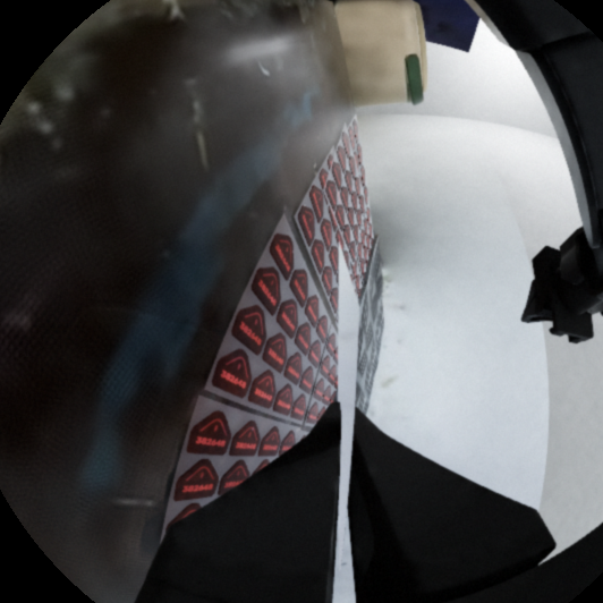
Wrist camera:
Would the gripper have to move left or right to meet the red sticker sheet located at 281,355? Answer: Left.
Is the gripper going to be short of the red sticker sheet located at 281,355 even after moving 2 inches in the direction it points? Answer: Yep.
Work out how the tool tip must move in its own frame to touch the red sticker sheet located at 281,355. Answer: Left 1.6 inches, down 0.9 inches, forward 3.9 inches.
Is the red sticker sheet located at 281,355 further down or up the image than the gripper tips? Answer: Up.
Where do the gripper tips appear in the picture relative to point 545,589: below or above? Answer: Above.
